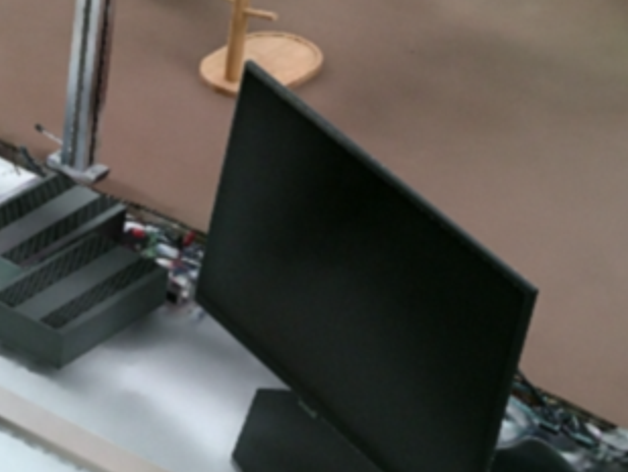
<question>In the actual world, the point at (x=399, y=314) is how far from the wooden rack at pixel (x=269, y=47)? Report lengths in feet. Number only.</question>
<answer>4.1</answer>
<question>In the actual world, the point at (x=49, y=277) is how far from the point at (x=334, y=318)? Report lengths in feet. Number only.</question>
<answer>1.7</answer>
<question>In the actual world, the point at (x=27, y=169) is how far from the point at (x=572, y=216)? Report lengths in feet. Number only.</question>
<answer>2.5</answer>
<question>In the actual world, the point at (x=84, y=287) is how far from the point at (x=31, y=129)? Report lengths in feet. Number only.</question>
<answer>1.6</answer>
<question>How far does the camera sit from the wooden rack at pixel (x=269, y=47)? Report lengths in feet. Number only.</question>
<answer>15.7</answer>
